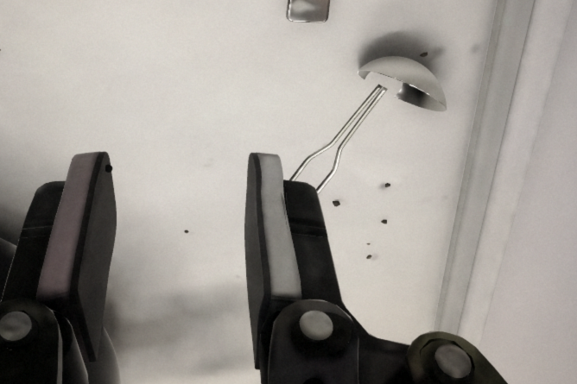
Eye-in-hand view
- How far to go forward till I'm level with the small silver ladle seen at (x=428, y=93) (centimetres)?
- 10 centimetres along the approach axis.
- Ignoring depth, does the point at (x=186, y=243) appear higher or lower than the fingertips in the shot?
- In the shot, the point at (x=186, y=243) appears lower than the fingertips.
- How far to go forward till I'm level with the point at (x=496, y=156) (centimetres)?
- 11 centimetres along the approach axis.
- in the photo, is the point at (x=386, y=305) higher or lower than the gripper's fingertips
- The point at (x=386, y=305) is lower in the photo.
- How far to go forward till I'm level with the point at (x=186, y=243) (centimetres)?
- 13 centimetres along the approach axis.
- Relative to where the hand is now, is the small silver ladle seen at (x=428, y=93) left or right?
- For the small silver ladle seen at (x=428, y=93), it's right.
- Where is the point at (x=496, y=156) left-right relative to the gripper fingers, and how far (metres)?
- Roughly 0.13 metres to the right.
